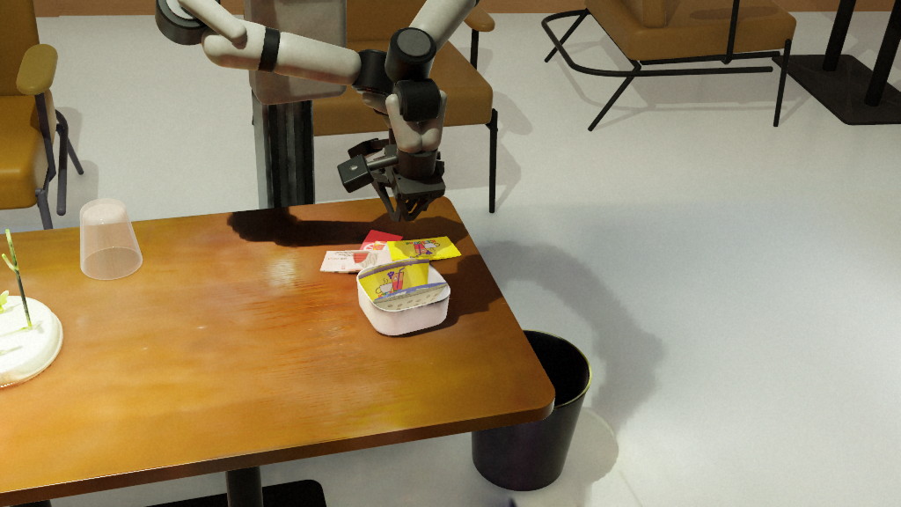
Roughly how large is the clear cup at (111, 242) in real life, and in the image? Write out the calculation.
True span: about 12.8 cm
Edges: (111, 199), (111, 279)
Span in the image = 279 - 199 = 80 px
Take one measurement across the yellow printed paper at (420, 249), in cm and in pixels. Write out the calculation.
True span: about 11.5 cm
Edges: (389, 252), (454, 246)
Span in the image = sqrt((454 - 389)^2 + (252 - 246)^2) = 65 px
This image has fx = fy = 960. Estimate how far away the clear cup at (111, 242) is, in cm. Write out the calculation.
Distance from the camera = focal length * true span / span in the image = 960 * 12.8 / 80 = 153.6 cm
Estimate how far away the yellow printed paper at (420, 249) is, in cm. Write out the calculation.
Distance from the camera = focal length * true span / span in the image = 960 * 11.5 / 65 = 169.8 cm
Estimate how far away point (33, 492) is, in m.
1.166
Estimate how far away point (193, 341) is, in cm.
140.7
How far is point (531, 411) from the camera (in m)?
1.327
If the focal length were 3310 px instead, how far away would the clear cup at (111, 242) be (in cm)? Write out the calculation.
Distance from the camera = focal length * true span / span in the image = 3310 * 12.8 / 80 = 529.6 cm
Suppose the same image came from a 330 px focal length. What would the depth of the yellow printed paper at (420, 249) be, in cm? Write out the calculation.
Distance from the camera = focal length * true span / span in the image = 330 * 11.5 / 65 = 58.4 cm
